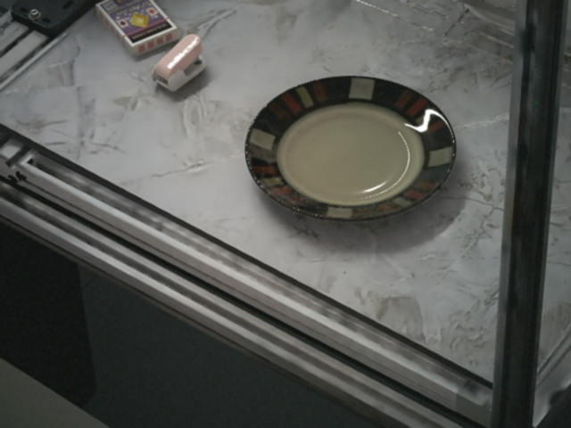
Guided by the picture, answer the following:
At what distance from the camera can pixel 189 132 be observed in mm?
2271

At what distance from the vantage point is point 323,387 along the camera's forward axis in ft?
6.877

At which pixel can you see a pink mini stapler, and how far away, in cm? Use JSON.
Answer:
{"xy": [187, 58], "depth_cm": 230.7}

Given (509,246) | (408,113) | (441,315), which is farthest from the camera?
(408,113)

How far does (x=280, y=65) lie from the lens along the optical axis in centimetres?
234.3

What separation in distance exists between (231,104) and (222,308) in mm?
269

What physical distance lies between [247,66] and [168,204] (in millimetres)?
233

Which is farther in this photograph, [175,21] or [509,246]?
[175,21]

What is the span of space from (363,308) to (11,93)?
51.3cm

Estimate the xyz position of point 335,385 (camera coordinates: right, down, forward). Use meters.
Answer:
(0.051, 0.174, 2.070)

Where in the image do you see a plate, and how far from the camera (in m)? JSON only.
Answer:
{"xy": [366, 125], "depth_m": 2.258}

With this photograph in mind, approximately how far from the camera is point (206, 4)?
242.2 cm

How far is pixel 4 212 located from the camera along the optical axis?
89.21 inches

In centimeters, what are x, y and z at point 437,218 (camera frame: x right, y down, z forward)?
(16.1, 0.5, 216.6)

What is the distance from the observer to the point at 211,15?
2.408 metres

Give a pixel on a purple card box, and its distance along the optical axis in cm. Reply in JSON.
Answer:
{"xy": [149, 23], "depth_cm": 237.4}

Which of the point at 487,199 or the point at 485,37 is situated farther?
the point at 485,37

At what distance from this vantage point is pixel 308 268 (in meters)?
2.123

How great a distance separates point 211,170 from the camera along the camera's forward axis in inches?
87.72

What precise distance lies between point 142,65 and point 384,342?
0.484 meters
